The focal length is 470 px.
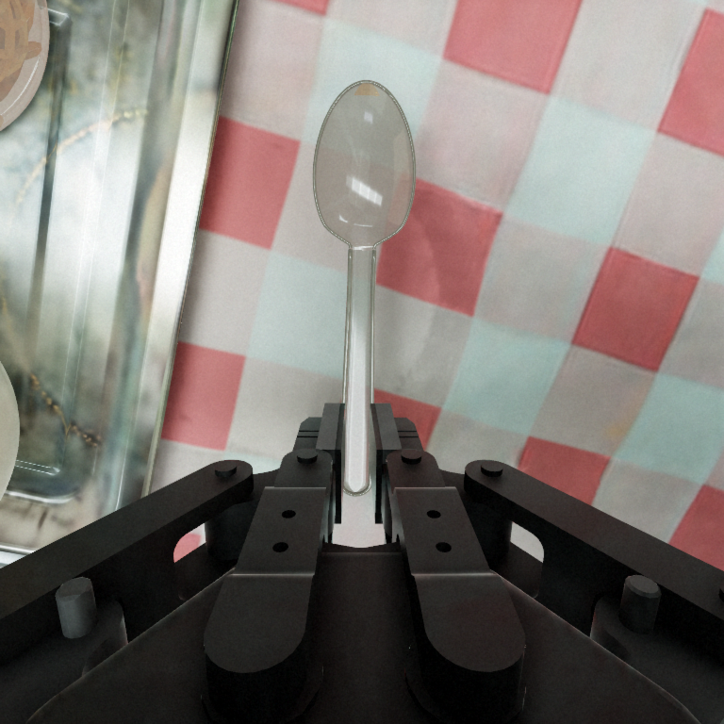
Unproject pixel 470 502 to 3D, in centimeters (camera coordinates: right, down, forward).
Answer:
(2.4, 3.2, 10.6)

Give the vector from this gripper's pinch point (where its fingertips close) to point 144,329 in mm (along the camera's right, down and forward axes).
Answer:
(-75, -36, 13)

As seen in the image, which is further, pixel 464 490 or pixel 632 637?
pixel 464 490

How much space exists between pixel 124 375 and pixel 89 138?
83 mm

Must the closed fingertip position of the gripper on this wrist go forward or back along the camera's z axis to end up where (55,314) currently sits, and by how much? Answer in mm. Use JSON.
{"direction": "forward", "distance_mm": 22}

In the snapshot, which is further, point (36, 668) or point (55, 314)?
point (55, 314)

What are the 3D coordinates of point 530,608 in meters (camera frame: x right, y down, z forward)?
(0.025, 0.037, 0.071)

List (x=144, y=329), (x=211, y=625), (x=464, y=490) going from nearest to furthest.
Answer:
(x=211, y=625)
(x=464, y=490)
(x=144, y=329)

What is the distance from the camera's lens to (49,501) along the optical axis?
0.196m

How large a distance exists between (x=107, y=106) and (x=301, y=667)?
17.7 centimetres

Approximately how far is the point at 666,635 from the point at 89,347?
0.627 feet

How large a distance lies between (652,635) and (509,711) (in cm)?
3.5

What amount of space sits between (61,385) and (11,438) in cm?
3.2

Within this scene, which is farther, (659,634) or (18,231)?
(18,231)

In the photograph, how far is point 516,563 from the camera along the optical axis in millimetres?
108

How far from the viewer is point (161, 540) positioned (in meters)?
0.088

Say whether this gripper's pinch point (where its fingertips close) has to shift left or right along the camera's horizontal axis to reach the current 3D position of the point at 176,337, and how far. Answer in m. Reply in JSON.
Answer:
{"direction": "left", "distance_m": 0.064}

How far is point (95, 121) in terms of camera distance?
15.9 centimetres

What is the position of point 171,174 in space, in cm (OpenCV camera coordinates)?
(-6.2, -6.1, 15.3)

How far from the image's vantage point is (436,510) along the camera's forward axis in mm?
85

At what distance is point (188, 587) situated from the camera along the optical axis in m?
0.100

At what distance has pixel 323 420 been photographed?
13.9 centimetres

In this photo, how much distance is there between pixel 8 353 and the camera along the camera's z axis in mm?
179

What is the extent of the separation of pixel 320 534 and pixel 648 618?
0.053 metres

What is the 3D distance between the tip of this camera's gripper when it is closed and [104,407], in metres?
0.106

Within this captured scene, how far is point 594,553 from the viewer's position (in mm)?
84

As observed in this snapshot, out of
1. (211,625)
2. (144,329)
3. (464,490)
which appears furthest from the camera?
(144,329)
